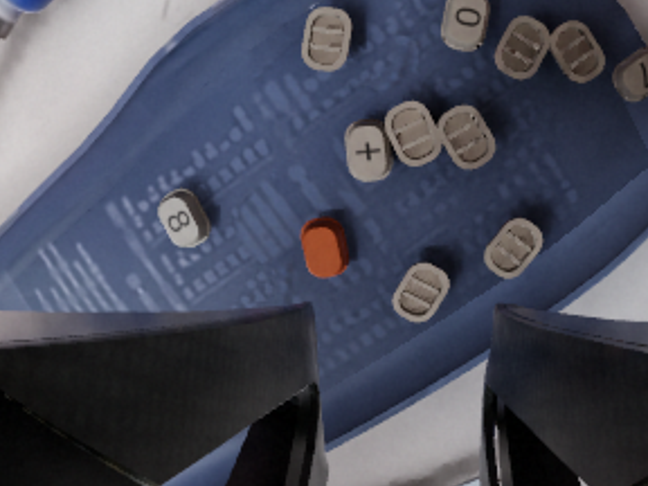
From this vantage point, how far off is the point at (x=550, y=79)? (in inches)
4.0 in

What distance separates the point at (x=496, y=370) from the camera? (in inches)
2.3 in

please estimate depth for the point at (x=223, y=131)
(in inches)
4.4 in

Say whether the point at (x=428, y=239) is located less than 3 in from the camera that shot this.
no

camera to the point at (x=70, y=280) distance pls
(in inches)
4.9 in

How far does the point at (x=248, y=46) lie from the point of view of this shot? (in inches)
4.2 in

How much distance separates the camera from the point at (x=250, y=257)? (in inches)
4.6 in

